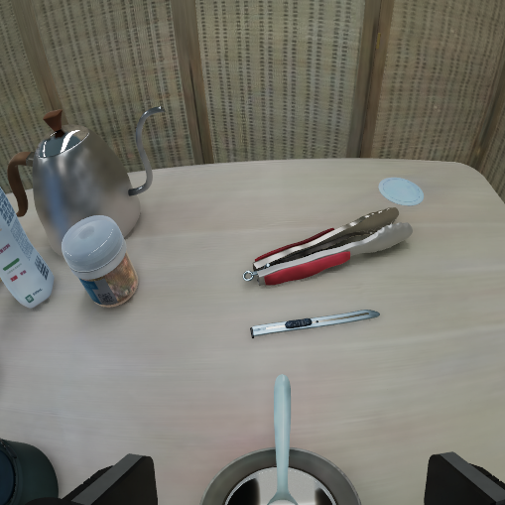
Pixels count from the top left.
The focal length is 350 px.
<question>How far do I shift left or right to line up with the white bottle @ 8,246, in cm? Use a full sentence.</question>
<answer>The left-right offset of the white bottle @ 8,246 with respect to the end effector is 31.4 centimeters to the left.</answer>
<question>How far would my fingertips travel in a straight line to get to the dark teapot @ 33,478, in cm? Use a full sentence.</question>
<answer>The Euclidean distance from the gripper fingertips to the dark teapot @ 33,478 is 27.8 centimeters.</answer>
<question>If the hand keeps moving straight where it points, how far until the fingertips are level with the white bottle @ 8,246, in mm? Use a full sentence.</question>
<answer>Counting only the direction the gripper points, the white bottle @ 8,246 is ahead of the jaw tips by 199 millimeters.</answer>
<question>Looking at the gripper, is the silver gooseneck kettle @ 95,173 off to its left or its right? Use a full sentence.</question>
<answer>To center on the silver gooseneck kettle @ 95,173, the arm must translate left.</answer>
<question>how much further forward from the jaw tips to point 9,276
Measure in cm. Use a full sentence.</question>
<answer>The approach-axis offset between the TCP and point 9,276 is 22.2 centimeters.</answer>
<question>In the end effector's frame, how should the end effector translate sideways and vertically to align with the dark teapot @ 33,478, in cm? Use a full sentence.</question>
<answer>To line the gripper up with the dark teapot @ 33,478 in its own frame, it should move 22.4 centimeters to the left and 9.9 centimeters down.</answer>
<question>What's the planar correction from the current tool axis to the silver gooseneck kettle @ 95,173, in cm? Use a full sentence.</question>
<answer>Aligning the claw with the silver gooseneck kettle @ 95,173 in the gripper's own frame takes 23.9 centimeters to the left and 22.6 centimeters up.</answer>
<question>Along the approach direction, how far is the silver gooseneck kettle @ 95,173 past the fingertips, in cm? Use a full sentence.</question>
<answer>The gripper's remaining advance to be level with the silver gooseneck kettle @ 95,173 is 26.0 centimeters.</answer>
